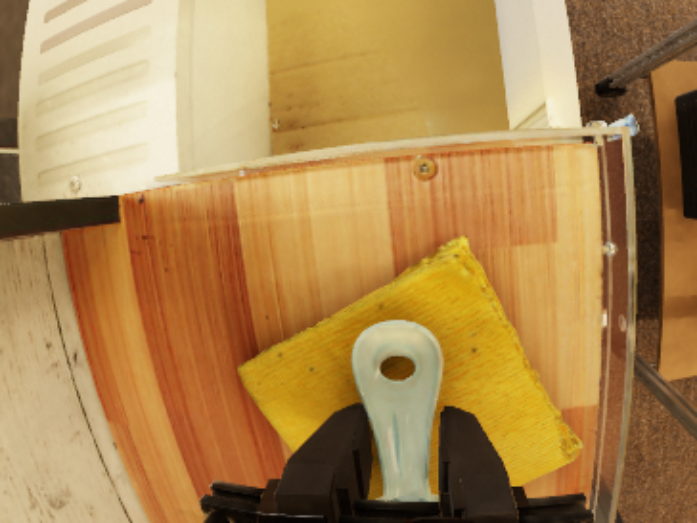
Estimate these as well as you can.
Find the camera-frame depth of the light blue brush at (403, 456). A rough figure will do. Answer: Seen from the camera, the light blue brush at (403, 456) lies at a depth of 13 cm.
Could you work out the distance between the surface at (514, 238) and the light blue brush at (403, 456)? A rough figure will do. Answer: In the real scene, the surface at (514, 238) and the light blue brush at (403, 456) are separated by 8 cm, point to point.
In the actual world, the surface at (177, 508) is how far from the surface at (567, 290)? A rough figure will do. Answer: The distance from the surface at (177, 508) to the surface at (567, 290) is 23 cm.
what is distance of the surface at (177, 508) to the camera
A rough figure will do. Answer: Looking through the camera, the surface at (177, 508) is about 21 cm away.
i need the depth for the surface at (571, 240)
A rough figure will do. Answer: The distance from the camera to the surface at (571, 240) is 14 cm.
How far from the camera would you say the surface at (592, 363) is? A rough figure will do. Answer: The camera sees the surface at (592, 363) at a depth of 14 cm.
